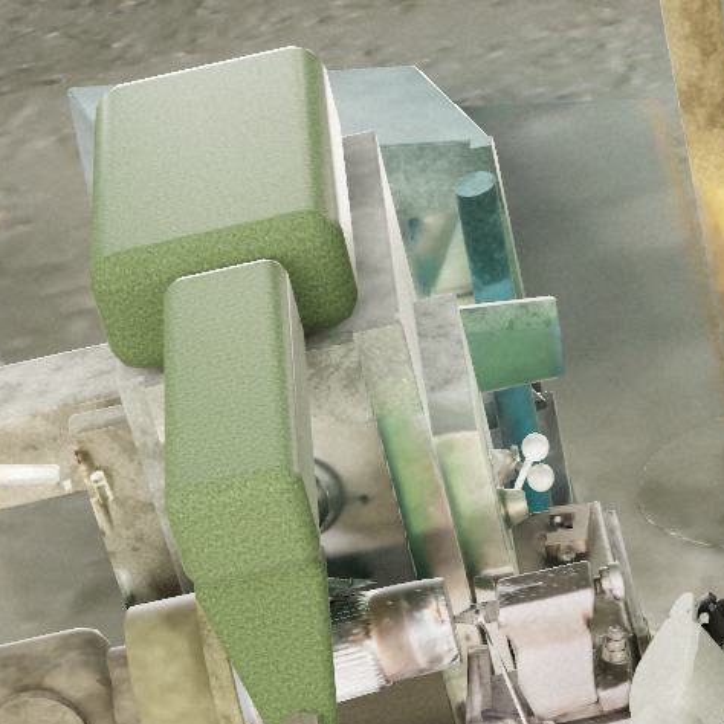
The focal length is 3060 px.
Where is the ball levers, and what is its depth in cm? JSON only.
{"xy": [512, 497], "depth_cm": 407.1}
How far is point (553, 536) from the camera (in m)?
4.372
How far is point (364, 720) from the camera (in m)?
4.097
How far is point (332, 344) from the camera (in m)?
3.777
